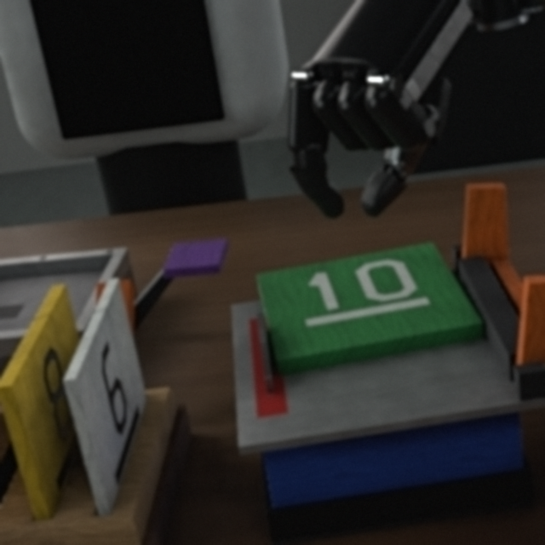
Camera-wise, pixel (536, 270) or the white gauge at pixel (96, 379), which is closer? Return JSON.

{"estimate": "white gauge at pixel (96, 379)"}

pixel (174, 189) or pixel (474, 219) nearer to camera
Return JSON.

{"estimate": "pixel (474, 219)"}

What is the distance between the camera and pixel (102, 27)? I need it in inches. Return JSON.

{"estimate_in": 39.9}

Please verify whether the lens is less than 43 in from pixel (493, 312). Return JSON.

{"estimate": true}

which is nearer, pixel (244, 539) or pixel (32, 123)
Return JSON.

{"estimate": "pixel (244, 539)"}

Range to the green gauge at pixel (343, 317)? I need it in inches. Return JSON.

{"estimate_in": 24.5}

